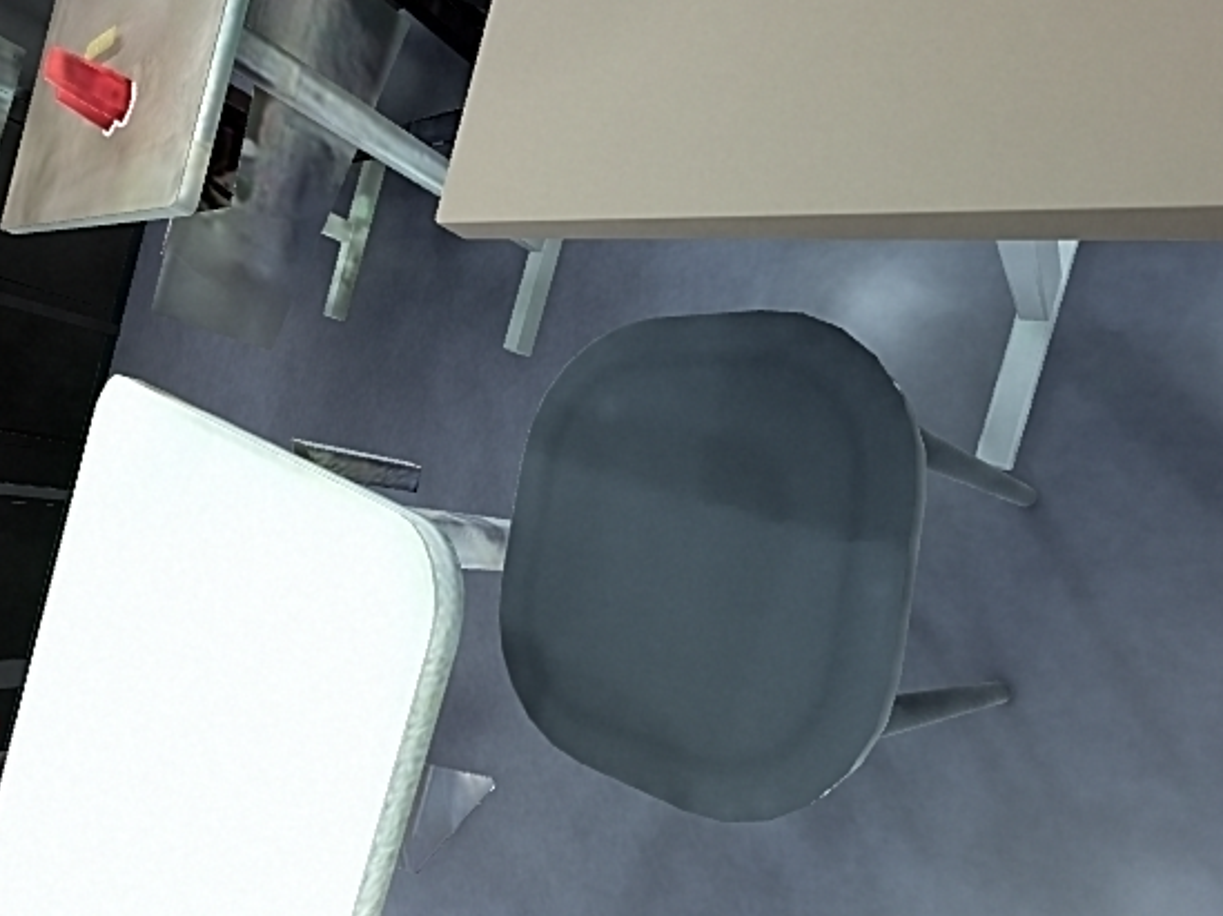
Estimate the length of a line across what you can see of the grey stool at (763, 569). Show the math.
Actual size ≈ 30.4 cm
Opposite edges: (732, 822), (796, 312)
Size in the image = sqrt((796 - 732)^2 + (822 - 312)^2) = 514 px
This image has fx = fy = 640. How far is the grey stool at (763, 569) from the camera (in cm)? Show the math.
Distance = focal length * actual size / size in the image = 640 * 30.4 / 514 = 37.9 cm
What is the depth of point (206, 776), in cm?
41.6
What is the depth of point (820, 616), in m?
0.36
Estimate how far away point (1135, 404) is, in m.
0.88
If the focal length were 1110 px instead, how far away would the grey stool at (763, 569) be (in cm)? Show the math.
Distance = focal length * actual size / size in the image = 1110 * 30.4 / 514 = 65.6 cm
